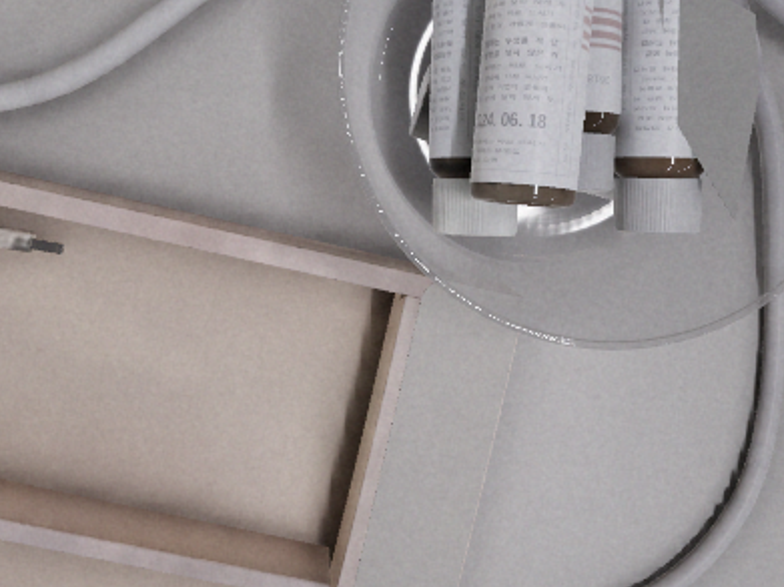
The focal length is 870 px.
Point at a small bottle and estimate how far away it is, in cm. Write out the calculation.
Location: (510, 143)
Edges: (481, 51), (587, 61)
Size in pixels = √((587 − 481)² + (61 − 51)²) = 106 px
Real size ≈ 2.3 cm
Distance = focal length × real size / size in pixels = 870 × 2.3 / 106 = 18.9 cm
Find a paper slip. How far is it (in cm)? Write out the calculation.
Location: (728, 49)
Edges: (678, 96), (757, 96)
Size in pixels = 757 − 678 = 79 px
Real size ≈ 1.8 cm
Distance = focal length × real size / size in pixels = 870 × 1.8 / 79 = 19.8 cm
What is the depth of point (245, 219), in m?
0.25
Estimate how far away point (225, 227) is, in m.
0.23
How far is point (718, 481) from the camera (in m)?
0.26
